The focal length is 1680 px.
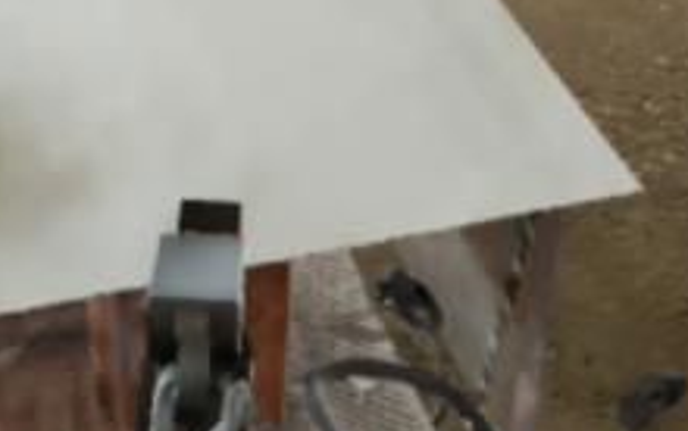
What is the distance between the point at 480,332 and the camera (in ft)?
2.708

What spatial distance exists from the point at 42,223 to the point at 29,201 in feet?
0.044

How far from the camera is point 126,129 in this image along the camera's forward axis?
0.658 metres

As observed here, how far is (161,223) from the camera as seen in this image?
61.7 cm

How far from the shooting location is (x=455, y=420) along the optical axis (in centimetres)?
221.4

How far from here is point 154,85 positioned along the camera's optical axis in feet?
2.233

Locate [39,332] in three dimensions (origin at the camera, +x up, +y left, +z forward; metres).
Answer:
(-0.057, 0.149, 0.824)

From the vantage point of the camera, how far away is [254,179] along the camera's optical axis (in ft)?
2.099

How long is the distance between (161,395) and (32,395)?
1.216 ft

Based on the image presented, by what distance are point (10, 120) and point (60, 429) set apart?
0.262 meters

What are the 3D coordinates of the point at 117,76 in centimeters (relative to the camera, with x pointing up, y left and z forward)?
(5.7, 9.3, 68.4)

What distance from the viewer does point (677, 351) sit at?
2340 millimetres

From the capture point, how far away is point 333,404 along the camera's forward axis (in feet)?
3.136

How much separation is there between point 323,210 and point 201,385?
14.6 cm

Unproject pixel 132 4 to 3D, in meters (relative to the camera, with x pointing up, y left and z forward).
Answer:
(0.091, 0.091, 0.724)

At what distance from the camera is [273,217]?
62.4cm
